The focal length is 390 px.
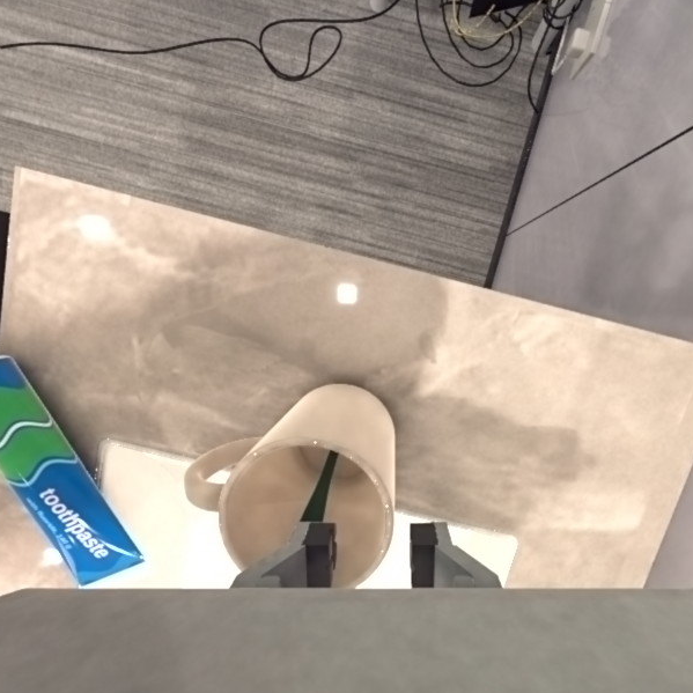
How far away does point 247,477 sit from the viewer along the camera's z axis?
189 mm

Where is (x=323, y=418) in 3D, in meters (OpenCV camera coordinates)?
(-0.008, 0.036, 0.188)

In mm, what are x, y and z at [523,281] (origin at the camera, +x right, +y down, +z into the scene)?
(355, -120, 721)

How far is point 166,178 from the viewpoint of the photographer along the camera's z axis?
3.605ft

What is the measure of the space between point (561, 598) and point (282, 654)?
6.8cm

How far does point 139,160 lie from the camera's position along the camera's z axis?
1.104 m

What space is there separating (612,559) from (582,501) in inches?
2.10

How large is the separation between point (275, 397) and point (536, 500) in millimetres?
203

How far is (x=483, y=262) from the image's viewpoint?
3.286ft

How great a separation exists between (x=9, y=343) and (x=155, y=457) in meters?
0.128

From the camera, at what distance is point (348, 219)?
1041mm

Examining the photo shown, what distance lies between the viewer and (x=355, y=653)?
0.079 meters

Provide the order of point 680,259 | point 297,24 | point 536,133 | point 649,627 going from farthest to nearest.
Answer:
point 297,24
point 536,133
point 680,259
point 649,627

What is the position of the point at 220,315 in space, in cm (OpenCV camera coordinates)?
(-8.0, -1.9, 28.0)

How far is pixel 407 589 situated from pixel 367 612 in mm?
14

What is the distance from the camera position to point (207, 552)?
1.458 feet

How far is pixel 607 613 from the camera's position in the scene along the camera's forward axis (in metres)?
0.082

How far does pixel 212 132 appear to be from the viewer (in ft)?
3.510

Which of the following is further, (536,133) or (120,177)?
(120,177)

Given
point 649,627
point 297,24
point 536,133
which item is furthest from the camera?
point 297,24

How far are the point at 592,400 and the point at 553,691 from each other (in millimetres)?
230

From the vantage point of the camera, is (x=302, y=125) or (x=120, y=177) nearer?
(x=302, y=125)
